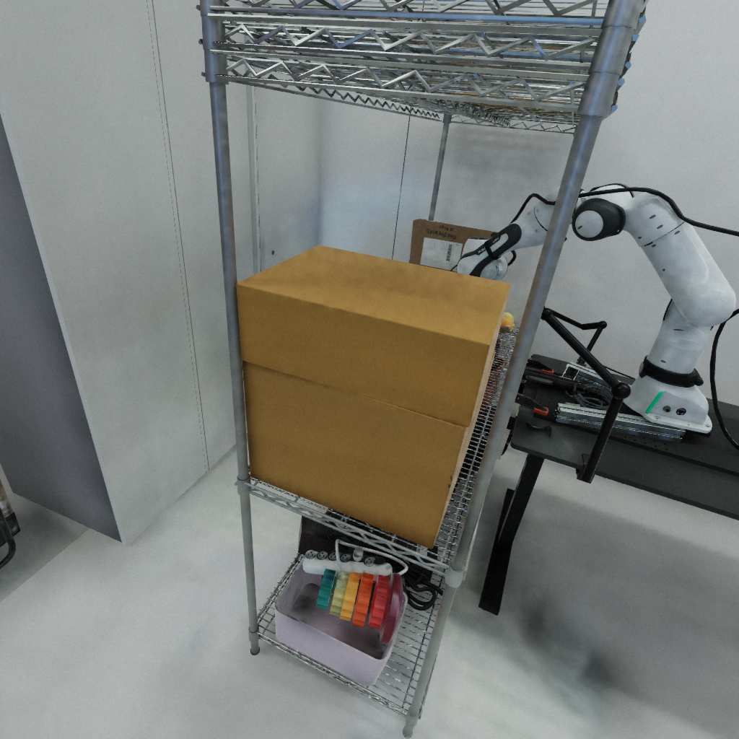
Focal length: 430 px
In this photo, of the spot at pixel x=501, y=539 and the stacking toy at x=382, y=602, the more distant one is the spot at pixel x=501, y=539.
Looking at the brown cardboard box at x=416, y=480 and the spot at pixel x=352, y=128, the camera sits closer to the brown cardboard box at x=416, y=480.
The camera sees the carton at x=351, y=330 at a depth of 2.3 feet.
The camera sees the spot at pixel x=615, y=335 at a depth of 6.1 feet.
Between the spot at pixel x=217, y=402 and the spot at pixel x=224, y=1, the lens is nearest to the spot at pixel x=224, y=1.
